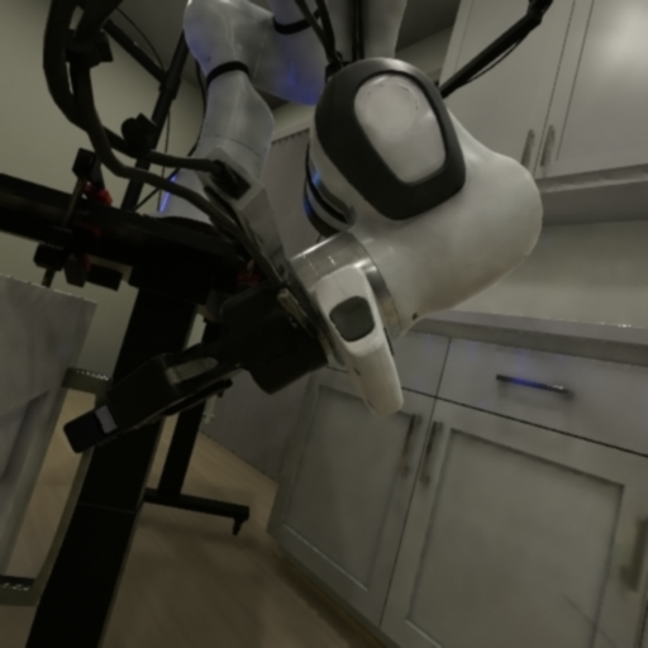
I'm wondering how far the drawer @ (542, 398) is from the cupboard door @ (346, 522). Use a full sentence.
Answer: The distance of the cupboard door @ (346, 522) from the drawer @ (542, 398) is about 647 millimetres.
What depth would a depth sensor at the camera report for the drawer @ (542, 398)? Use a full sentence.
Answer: The range from the camera to the drawer @ (542, 398) is 895 millimetres.
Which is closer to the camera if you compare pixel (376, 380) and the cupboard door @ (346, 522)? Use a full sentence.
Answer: Comparing pixel (376, 380) and the cupboard door @ (346, 522), the smaller distance from the camera belongs to pixel (376, 380).
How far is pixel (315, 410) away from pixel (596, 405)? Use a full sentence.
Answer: The Euclidean distance from pixel (315, 410) to pixel (596, 405) measures 812 millimetres.
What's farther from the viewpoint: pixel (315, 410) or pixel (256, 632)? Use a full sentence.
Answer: Checking pixel (315, 410) against pixel (256, 632), the farther from the camera turns out to be pixel (315, 410).
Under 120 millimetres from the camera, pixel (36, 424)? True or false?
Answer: False.
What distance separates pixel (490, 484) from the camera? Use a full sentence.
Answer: The distance from the camera to pixel (490, 484) is 930 millimetres.
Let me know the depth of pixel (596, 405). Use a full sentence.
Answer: The camera's distance to pixel (596, 405) comes out to 822 millimetres.
